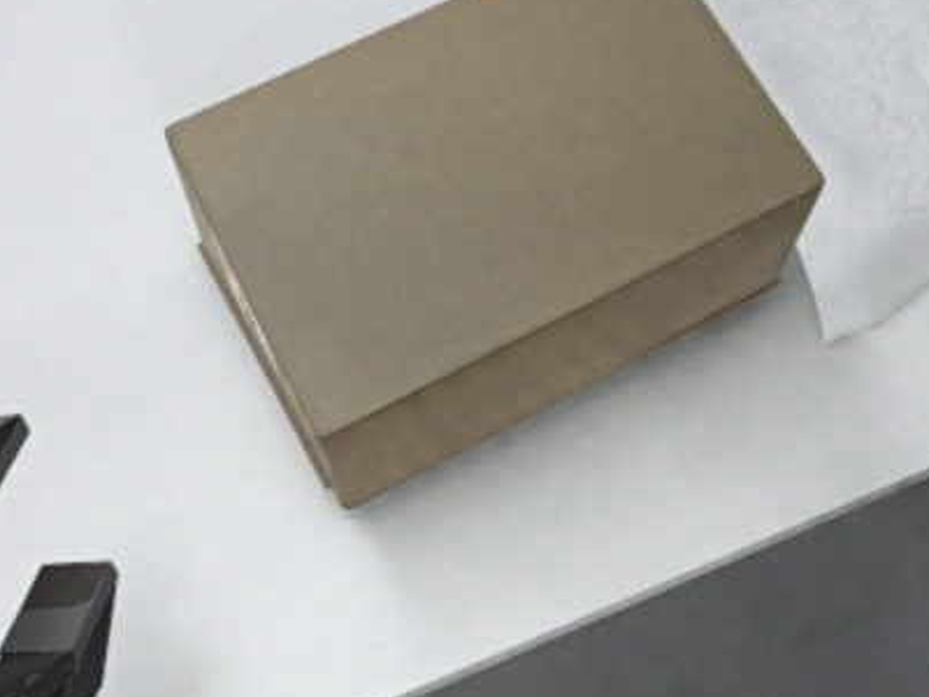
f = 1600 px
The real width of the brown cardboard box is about 0.23m.
